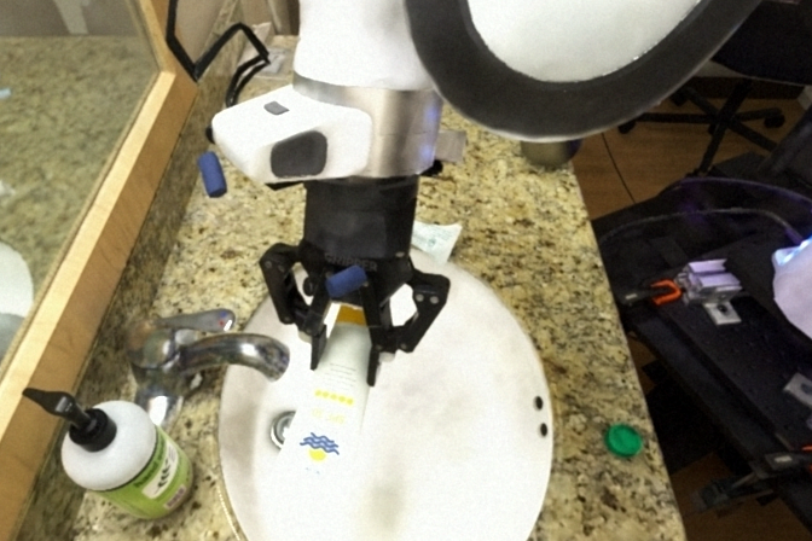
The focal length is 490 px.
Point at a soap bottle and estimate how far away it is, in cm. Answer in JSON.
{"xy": [152, 467], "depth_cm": 38.3}
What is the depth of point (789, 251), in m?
0.654
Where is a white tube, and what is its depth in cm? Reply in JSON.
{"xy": [330, 411], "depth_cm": 37.5}
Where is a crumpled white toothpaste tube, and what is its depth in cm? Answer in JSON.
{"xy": [441, 237], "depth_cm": 60.0}
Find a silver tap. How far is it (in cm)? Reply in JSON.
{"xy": [149, 342], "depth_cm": 43.9}
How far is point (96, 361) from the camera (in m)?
0.473
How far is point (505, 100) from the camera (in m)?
0.157
